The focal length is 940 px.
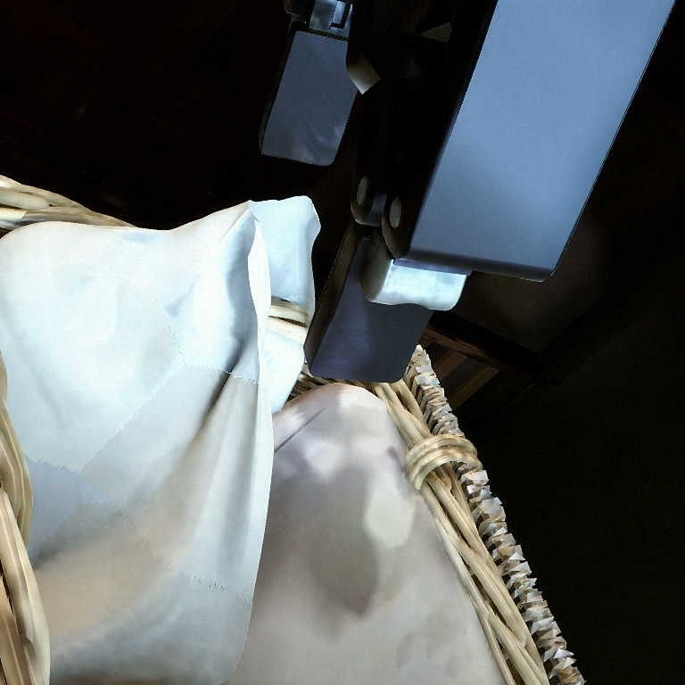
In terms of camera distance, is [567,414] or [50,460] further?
[567,414]

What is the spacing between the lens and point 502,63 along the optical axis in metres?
0.129

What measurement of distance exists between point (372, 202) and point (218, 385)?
30.9 centimetres

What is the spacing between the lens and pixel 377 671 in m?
0.509

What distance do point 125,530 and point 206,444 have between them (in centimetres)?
6.0

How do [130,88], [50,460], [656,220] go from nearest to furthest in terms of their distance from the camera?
[50,460], [130,88], [656,220]

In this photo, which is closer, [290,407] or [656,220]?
[290,407]

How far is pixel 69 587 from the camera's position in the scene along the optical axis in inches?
18.00

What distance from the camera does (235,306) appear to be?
451mm

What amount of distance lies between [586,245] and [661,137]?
25.7 cm

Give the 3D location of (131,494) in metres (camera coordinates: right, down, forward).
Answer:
(-0.104, 0.075, 0.462)

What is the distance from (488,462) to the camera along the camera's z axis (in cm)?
194.3

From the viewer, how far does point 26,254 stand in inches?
15.62

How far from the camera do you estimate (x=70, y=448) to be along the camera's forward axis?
0.437 m

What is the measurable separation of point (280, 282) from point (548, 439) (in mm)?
1427

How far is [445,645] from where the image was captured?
1.632ft

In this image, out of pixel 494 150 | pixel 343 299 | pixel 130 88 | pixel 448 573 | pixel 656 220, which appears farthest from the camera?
pixel 656 220

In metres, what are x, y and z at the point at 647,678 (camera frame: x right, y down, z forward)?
(0.516, 0.568, 1.582)

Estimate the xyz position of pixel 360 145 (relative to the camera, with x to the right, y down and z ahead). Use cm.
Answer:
(0.3, -3.5, 16.8)

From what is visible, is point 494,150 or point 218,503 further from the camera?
point 218,503

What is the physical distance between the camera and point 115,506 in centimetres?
46.4

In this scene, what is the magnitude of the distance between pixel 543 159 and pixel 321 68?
0.406 feet

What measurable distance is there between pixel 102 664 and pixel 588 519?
143.9 centimetres
